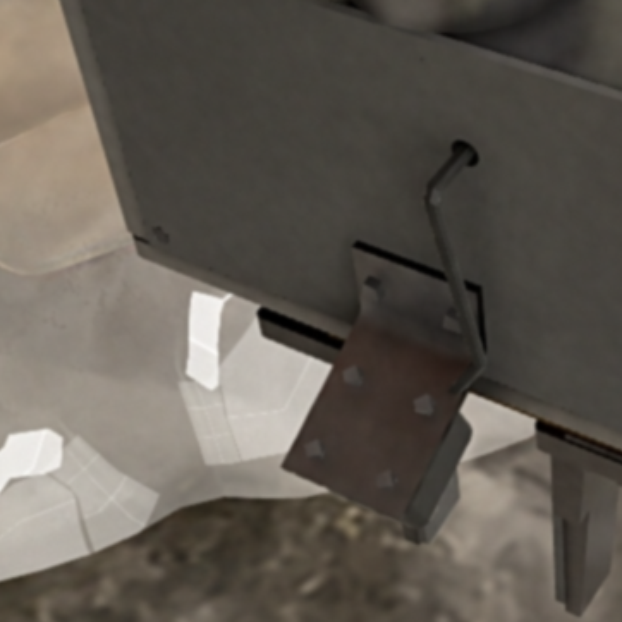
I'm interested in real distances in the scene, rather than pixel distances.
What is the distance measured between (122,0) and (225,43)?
0.023 meters

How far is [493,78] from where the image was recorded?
264mm

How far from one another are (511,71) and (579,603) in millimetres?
163

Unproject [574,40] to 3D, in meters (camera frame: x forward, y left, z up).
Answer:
(0.263, -0.041, 0.042)

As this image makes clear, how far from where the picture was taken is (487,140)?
10.82 inches

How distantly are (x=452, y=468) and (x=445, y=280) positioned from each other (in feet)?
0.134

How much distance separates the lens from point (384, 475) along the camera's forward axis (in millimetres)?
307

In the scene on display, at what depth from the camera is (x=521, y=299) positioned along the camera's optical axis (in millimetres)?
297

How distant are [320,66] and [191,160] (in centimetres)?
4.9

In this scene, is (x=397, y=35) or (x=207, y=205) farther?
(x=207, y=205)

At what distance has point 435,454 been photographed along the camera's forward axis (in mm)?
309

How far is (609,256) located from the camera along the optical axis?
276 mm

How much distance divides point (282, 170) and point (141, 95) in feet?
0.106

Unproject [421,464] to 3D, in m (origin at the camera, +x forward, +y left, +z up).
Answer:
(0.307, -0.020, -0.028)

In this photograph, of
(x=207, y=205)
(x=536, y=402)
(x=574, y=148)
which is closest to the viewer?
(x=574, y=148)

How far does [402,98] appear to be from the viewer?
280mm

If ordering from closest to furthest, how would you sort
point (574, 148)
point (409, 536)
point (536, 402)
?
1. point (574, 148)
2. point (536, 402)
3. point (409, 536)

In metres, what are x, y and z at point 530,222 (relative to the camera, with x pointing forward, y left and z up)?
(0.282, -0.037, 0.015)

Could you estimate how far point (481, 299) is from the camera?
30.3cm

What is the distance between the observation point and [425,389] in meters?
0.313

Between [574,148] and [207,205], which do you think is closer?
[574,148]

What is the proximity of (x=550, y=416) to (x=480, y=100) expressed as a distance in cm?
7.3

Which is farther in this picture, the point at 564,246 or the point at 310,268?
the point at 310,268
